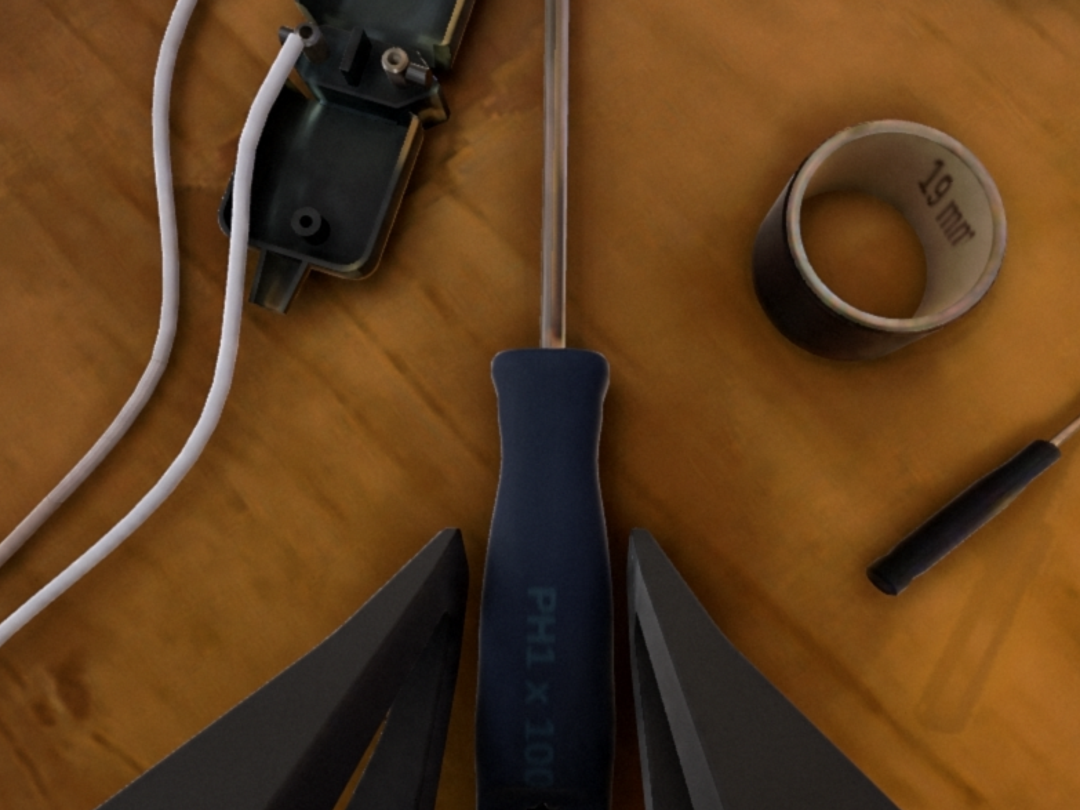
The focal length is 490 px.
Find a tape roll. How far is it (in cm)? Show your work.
Location: (968, 210)
Endpoints: (825, 139), (923, 336)
Span in the image = sqrt((923 - 825)^2 + (336 - 139)^2) = 220 px
Physical span: about 4.2 cm
Depth = focal length * physical span / span in the image = 490 * 4.2 / 220 = 9.4 cm
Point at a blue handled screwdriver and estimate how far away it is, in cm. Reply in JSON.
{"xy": [537, 798], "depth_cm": 8.1}
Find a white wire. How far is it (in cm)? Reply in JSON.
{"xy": [162, 86], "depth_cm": 10.9}
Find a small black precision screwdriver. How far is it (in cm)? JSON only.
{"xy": [951, 534], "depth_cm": 9.8}
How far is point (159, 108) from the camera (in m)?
0.108
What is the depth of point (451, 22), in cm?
10.3
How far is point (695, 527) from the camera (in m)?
0.106
